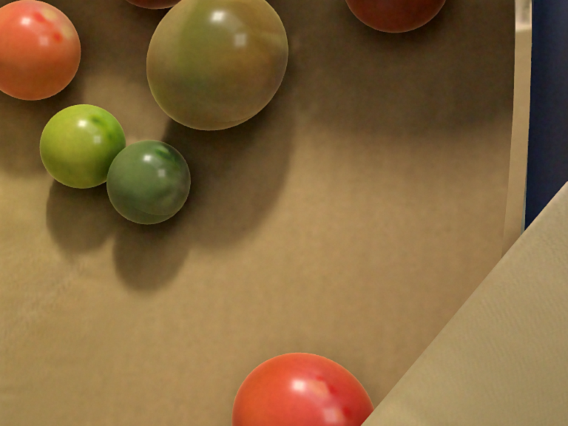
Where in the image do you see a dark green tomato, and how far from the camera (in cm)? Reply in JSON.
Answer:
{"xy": [156, 192], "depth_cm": 73.8}

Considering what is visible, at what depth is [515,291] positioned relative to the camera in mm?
549

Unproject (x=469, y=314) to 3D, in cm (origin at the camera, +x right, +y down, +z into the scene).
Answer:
(5.2, 2.8, 54.4)

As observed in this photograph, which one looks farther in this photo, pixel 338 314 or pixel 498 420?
pixel 338 314

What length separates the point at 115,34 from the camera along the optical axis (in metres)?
0.80

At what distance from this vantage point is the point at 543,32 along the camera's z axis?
761 mm

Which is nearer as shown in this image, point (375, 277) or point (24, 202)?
point (375, 277)

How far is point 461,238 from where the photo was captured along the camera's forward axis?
73.0 centimetres

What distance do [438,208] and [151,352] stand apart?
0.400 feet

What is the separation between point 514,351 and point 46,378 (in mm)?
265

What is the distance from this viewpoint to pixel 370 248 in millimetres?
737

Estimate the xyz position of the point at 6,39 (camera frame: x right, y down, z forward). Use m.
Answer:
(-0.109, -0.068, 0.766)

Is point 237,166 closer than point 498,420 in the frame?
No

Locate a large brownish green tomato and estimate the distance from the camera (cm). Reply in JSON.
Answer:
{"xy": [245, 64], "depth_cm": 72.7}

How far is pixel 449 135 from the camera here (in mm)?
747

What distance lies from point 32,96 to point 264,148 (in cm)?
9.6

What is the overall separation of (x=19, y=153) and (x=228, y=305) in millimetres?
115

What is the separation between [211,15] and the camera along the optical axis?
72.8 cm

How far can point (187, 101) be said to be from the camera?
0.73m
